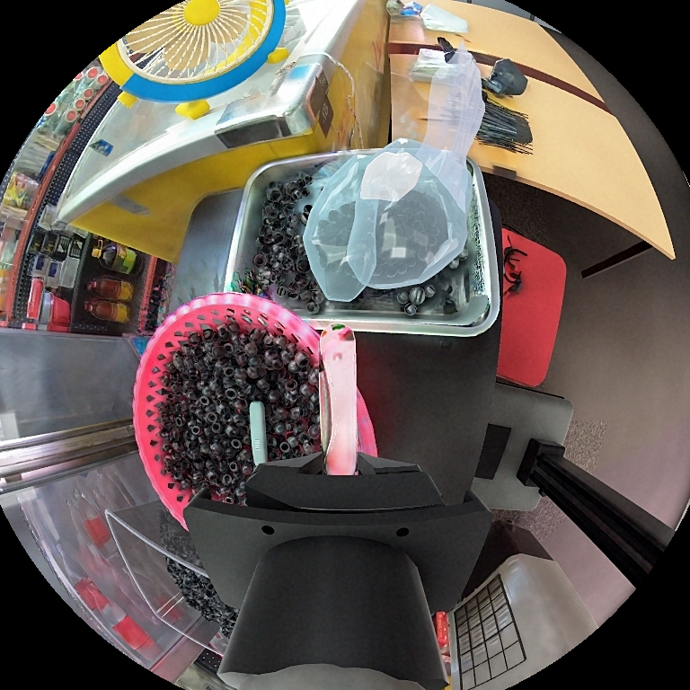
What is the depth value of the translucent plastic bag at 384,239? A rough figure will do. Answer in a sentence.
Seen from the camera, the translucent plastic bag at 384,239 lies at a depth of 23 cm.
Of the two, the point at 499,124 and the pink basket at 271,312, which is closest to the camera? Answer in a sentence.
Between the point at 499,124 and the pink basket at 271,312, the one that comes first in depth is the pink basket at 271,312.
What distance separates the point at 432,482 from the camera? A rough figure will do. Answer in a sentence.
The distance between the lens and the point at 432,482 is 8 cm.
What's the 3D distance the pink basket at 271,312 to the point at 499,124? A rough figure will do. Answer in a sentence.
The distance of the pink basket at 271,312 from the point at 499,124 is about 80 cm.
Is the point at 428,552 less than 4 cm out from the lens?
Nope
